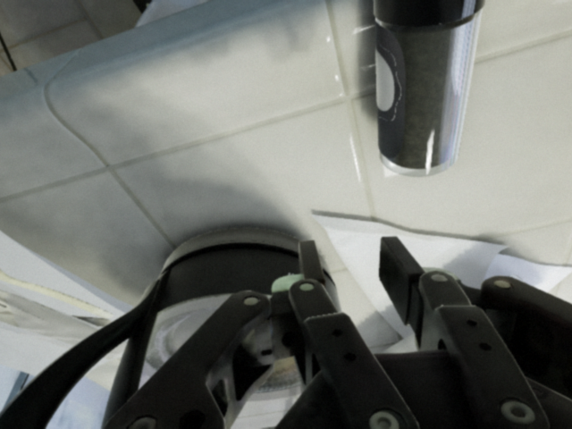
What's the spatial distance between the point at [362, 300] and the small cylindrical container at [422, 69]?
24.6 cm
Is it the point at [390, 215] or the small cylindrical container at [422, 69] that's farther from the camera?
the point at [390, 215]
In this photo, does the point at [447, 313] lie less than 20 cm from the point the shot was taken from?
yep
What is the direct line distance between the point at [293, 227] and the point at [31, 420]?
18.4 cm
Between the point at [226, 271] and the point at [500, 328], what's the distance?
16.7 cm
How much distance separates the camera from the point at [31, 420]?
17.6 cm
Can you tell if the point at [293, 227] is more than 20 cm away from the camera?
yep
